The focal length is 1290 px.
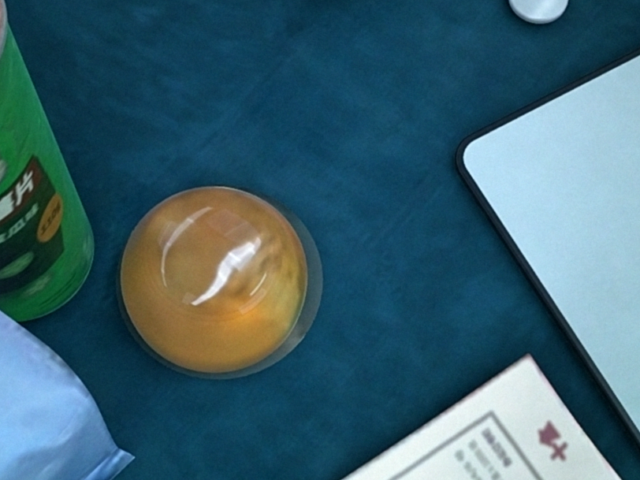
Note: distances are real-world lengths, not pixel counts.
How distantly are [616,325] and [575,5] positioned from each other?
0.170 meters

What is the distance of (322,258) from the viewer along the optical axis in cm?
59.6

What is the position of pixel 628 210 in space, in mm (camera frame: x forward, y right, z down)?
(604, 145, -14)

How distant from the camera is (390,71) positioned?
0.632 metres

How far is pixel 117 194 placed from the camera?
0.604 meters

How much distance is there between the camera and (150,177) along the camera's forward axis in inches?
23.93

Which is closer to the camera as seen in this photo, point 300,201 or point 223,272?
point 223,272

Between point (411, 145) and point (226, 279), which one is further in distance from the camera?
point (411, 145)

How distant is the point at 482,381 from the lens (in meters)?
0.578

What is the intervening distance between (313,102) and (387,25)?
0.057m

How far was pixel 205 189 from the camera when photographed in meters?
0.561

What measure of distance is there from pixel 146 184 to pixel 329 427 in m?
0.143

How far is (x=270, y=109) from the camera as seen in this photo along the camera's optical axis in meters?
0.623

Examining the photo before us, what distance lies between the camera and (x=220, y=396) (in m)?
0.571

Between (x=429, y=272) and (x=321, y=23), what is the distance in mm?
140

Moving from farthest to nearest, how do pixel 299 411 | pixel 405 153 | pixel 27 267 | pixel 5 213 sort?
pixel 405 153
pixel 299 411
pixel 27 267
pixel 5 213

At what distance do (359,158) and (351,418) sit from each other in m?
0.126

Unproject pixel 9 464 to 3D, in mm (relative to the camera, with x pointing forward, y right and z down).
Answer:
(458, -109, 79)

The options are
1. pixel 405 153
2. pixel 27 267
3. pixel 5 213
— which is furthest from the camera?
pixel 405 153

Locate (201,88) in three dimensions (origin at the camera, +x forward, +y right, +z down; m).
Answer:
(0.626, -0.057, -0.073)

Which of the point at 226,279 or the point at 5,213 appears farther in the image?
the point at 226,279

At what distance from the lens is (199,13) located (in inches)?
25.21

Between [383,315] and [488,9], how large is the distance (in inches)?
6.74
